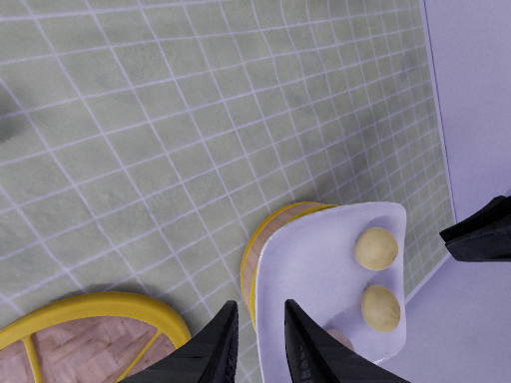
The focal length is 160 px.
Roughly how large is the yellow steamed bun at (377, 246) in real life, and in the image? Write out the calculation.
Physical size ≈ 5.3 cm
Edges: (367, 268), (386, 230)
Size in the image = √((386 − 367)² + (268 − 230)²) = 42 px
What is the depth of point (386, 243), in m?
0.184
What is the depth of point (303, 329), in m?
0.061
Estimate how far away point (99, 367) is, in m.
0.159
